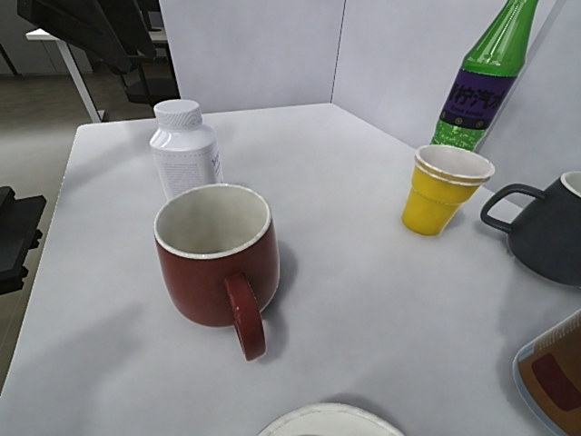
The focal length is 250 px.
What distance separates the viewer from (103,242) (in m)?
0.267

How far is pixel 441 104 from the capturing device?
42.3 centimetres

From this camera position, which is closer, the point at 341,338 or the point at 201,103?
the point at 341,338

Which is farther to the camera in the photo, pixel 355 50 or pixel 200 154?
pixel 355 50

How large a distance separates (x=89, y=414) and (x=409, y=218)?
0.330 m

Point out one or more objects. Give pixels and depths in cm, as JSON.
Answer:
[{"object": "red cup", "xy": [221, 248], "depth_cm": 25.4}, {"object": "dark grey mug", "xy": [558, 238], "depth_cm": 23.1}, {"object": "green soda bottle", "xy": [495, 55], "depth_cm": 26.3}, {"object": "yellow cup", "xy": [467, 171], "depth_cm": 28.0}, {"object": "white bottle", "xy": [176, 163], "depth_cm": 24.2}]

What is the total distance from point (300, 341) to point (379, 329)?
0.220 ft

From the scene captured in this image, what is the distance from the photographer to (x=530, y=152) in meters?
0.330

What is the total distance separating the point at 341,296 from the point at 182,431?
15.0 centimetres

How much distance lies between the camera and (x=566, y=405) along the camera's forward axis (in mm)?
132

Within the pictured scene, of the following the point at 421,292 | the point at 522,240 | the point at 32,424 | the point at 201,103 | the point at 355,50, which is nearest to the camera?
the point at 32,424

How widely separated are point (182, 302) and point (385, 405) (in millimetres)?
156

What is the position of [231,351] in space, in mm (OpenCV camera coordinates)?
(-46, 102, 191)

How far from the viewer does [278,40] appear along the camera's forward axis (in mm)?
591

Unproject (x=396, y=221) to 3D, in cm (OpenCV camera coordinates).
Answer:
(13.5, 0.4, 31.8)

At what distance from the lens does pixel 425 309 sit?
225 mm

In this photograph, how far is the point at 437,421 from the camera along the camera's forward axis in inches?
6.43

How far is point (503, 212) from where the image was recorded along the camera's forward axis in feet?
1.127
